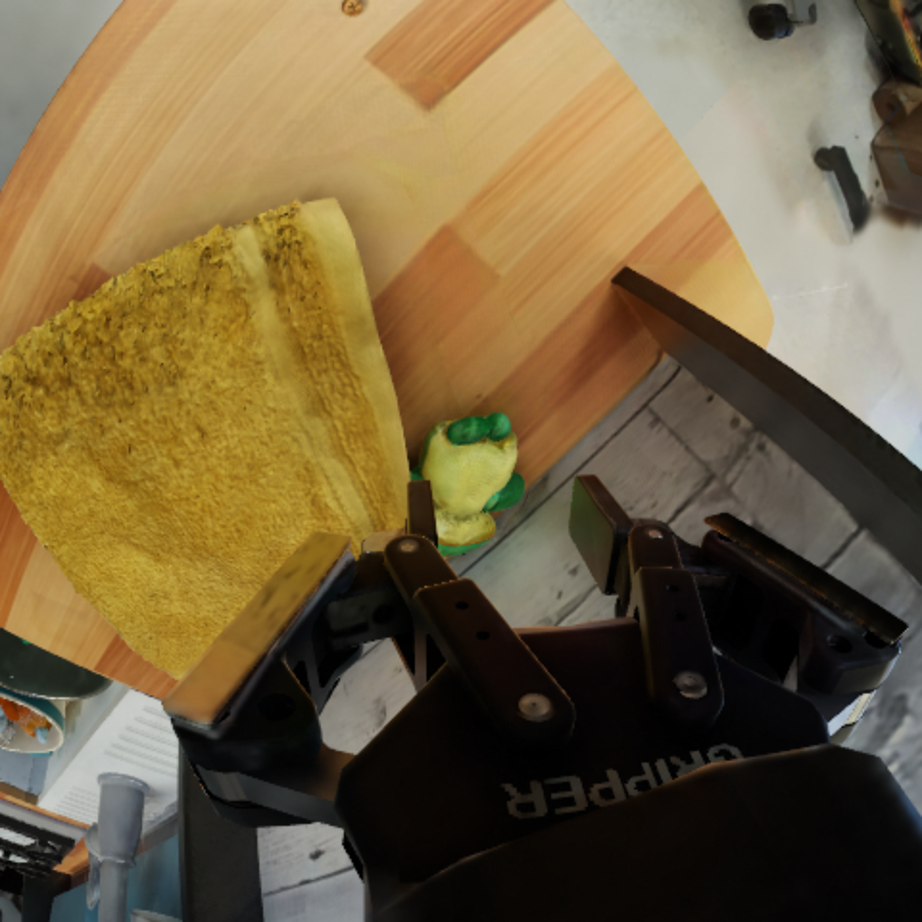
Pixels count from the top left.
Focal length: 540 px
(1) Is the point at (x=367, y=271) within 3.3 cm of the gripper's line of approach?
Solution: nope
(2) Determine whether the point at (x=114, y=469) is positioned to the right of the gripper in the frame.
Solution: nope
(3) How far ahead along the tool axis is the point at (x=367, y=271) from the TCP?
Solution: About 3.7 cm, forward only.
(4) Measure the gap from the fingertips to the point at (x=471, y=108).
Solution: It's 13.0 cm.
